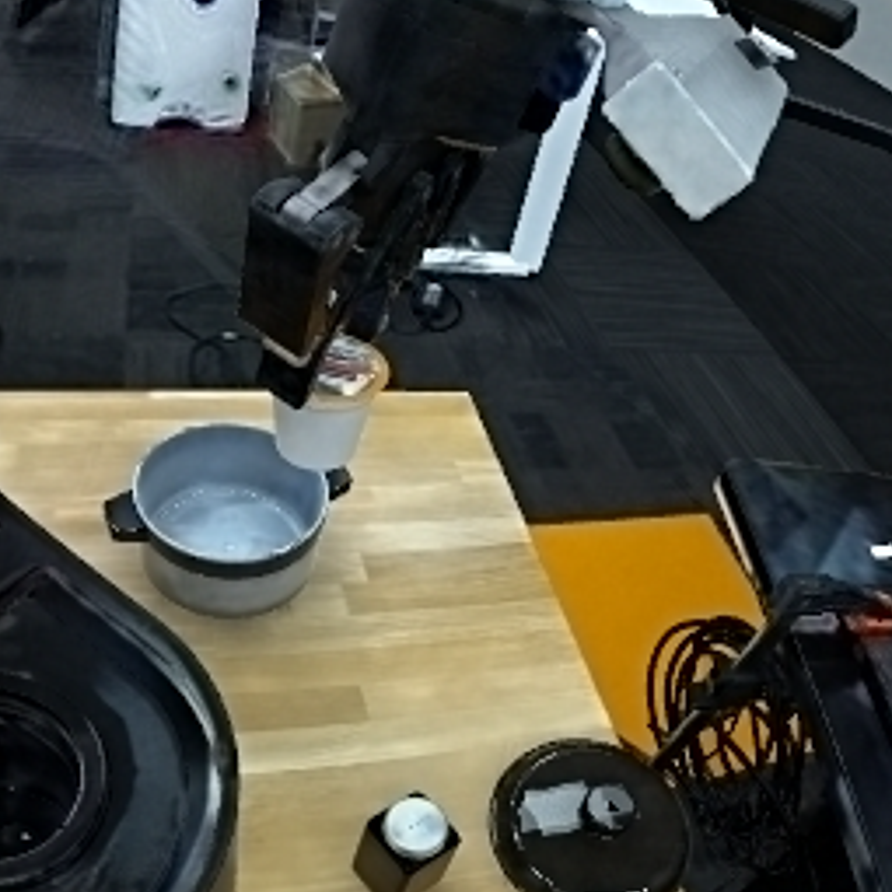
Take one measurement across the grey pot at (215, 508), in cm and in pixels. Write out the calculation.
Actual size: about 12.7 cm
Opposite edges: (133, 472), (314, 562)
Size in the image = sqrt((314 - 133)^2 + (562 - 472)^2) = 202 px
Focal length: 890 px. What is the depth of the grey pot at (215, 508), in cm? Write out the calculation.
Depth = focal length * actual size / size in the image = 890 * 12.7 / 202 = 56.0 cm
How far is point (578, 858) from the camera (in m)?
0.44
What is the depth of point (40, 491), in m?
0.58
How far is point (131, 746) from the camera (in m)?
0.18
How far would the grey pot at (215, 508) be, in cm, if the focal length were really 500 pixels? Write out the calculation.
Depth = focal length * actual size / size in the image = 500 * 12.7 / 202 = 31.4 cm
